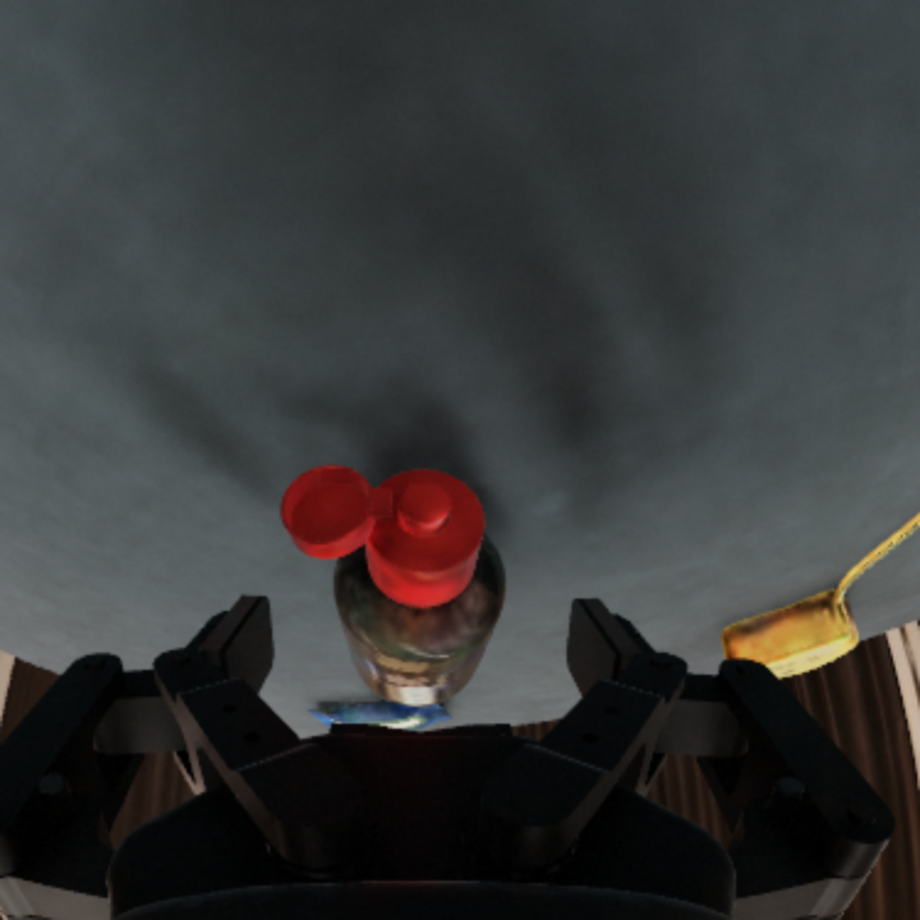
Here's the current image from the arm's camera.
Operator: find the forward offset of the yellow case at (x=810, y=641) from the fingertips along the gripper's pointing direction
A: 531 millimeters
B: 136 millimeters
C: 69 millimeters
D: 269 millimeters
Robot: C
Operator: find the forward offset of the spot at pixel (x=479, y=685) from the fingertips along the gripper's pointing direction
A: 182 millimeters
B: 366 millimeters
Robot: A
Operator: find the forward offset of the spot at pixel (x=840, y=646) from the fingertips along the gripper's pointing direction
A: 10 millimeters
B: 70 millimeters
C: 36 millimeters
D: 19 millimeters
Robot: B
Operator: find the forward offset of the spot at pixel (x=126, y=511) from the fingertips along the gripper's pointing direction
In mm, please.
Robot: 27 millimeters
Operator: lateral/vertical alignment correction for the yellow case at (x=810, y=641)
A: right 205 millimeters, up 57 millimeters
B: left 205 millimeters, up 57 millimeters
C: left 205 millimeters, down 57 millimeters
D: right 205 millimeters, down 57 millimeters
Robot: D
Operator: Gripper needs to face the spot at pixel (x=479, y=685). What's the shift across and up/down?
A: left 38 millimeters, down 132 millimeters
B: right 38 millimeters, down 132 millimeters
C: left 38 millimeters, up 132 millimeters
D: right 38 millimeters, up 132 millimeters
Robot: B
